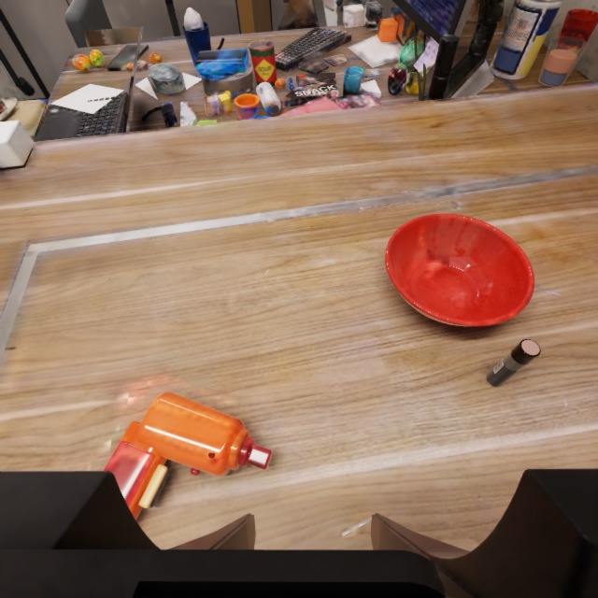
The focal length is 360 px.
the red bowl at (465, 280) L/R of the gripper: Right
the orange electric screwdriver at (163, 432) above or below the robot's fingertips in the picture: Above
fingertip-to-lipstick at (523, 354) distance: 26.8 cm
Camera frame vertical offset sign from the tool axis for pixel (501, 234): Up
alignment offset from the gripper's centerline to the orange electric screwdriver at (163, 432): Left: 12.7 cm, down: 8.4 cm
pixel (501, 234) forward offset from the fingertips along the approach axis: 33.1 cm
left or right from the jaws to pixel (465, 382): Right
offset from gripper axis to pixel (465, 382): Right: 16.9 cm, down: 8.0 cm
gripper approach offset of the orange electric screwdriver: 15.3 cm
